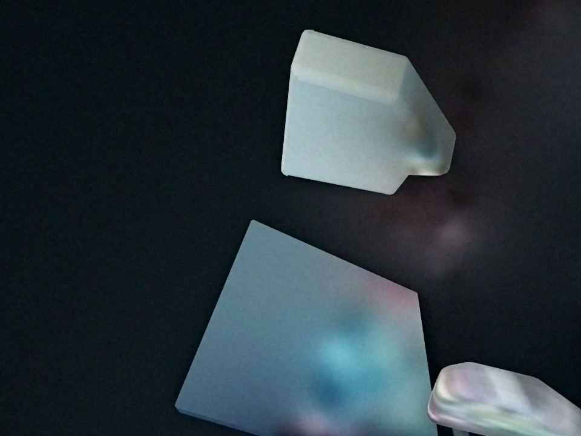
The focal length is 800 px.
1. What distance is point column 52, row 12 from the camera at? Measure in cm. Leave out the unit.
22.3
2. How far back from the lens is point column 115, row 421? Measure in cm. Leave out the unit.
16.4
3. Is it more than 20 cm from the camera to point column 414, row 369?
no
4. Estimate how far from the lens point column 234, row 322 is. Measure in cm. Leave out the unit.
16.8
